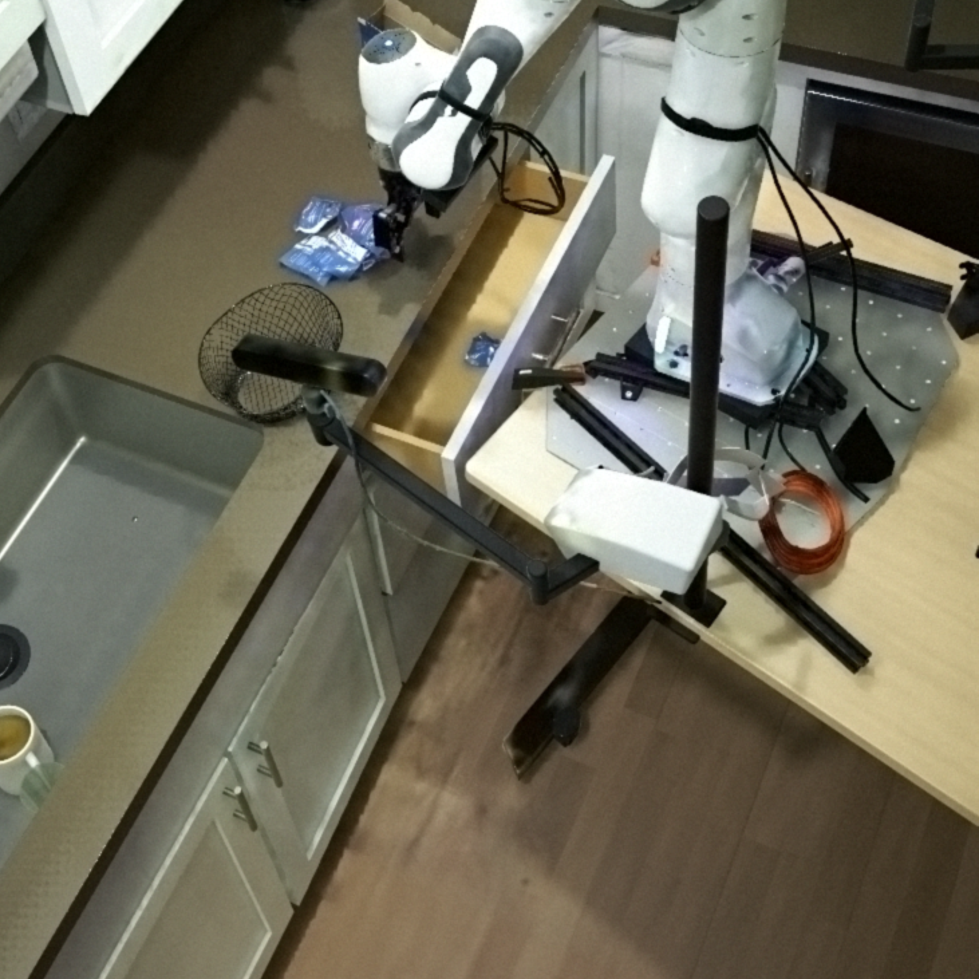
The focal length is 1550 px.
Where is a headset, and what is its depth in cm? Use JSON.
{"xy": [631, 535], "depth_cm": 159.9}
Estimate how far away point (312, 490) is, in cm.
200.9
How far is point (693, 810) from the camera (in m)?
2.583
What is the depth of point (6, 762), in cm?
196.1
